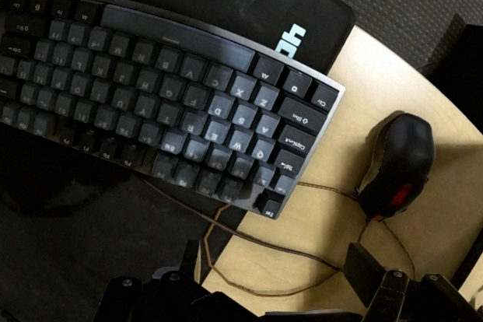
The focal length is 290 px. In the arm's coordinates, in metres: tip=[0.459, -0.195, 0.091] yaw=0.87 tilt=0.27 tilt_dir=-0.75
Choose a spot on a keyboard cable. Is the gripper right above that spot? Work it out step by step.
Keyboard cable: at (139, 175)
Spot straight below the gripper: (261, 183)
Gap right in the picture ≈ -0.111 m
Gap up in the picture ≈ -0.010 m (measured in the arm's xy plane; from this camera angle, the point appears above the landing spot)
Picture right, in the arm's axes = (cos(yaw), sin(yaw)) = (cos(0.87), sin(0.87)) = (0.645, 0.764)
Picture up, in the arm's axes = (-sin(yaw), cos(yaw)) = (-0.764, 0.645)
Move = gap right × picture right + gap up × picture up = -0.111 × (0.645, 0.764) + (-0.010) × (-0.764, 0.645) = (-0.064, -0.091) m
Target = tip + move = (0.459, -0.195) + (-0.064, -0.091) = (0.395, -0.286) m
Length of the move = √((-0.064)² + (-0.091)²) = 0.111 m
Lined up (within 0.02 m)? 0.111 ≥ 0.02, so no
